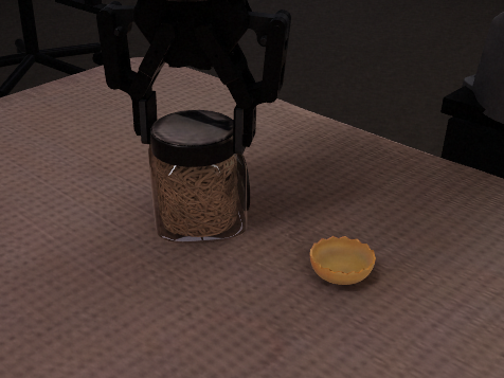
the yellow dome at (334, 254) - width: 4.9 cm
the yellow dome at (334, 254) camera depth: 54.5 cm
